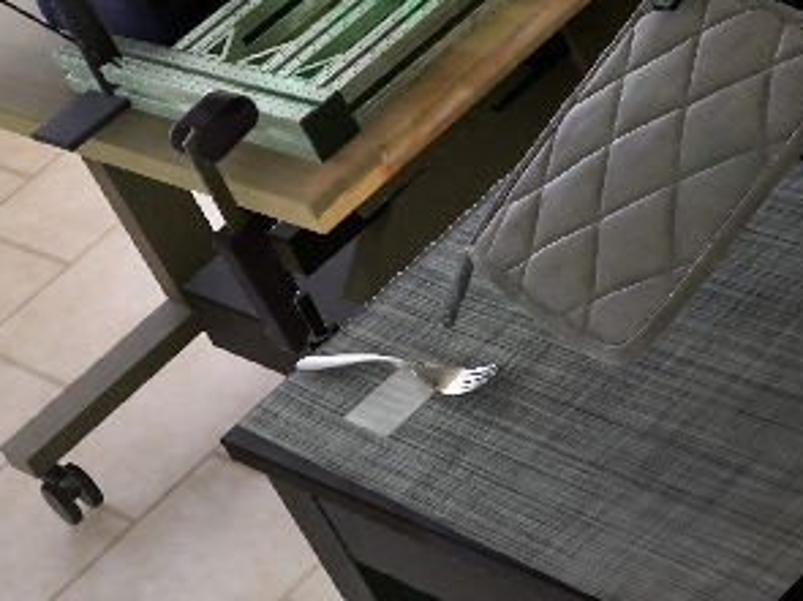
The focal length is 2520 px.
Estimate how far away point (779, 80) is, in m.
1.266
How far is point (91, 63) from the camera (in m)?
2.082
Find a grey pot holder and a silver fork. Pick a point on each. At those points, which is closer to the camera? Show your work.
Grey pot holder: at (679, 77), depth: about 133.1 cm
Silver fork: at (447, 384), depth: about 150.0 cm
Depths: 133.1 < 150.0
Closer: grey pot holder
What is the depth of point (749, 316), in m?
1.423
